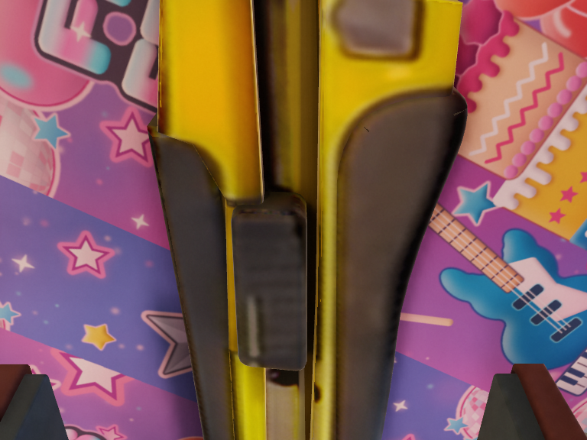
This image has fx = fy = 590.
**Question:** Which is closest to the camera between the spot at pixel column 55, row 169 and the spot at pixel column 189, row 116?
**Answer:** spot at pixel column 189, row 116

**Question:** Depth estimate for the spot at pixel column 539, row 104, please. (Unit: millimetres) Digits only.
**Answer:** 105

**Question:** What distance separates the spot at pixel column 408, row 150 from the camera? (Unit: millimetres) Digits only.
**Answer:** 89

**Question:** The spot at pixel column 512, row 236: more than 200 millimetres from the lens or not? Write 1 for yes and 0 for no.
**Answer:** 0

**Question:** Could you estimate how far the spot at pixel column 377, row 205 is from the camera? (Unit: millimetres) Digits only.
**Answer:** 93

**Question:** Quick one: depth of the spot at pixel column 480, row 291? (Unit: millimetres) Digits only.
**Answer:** 123

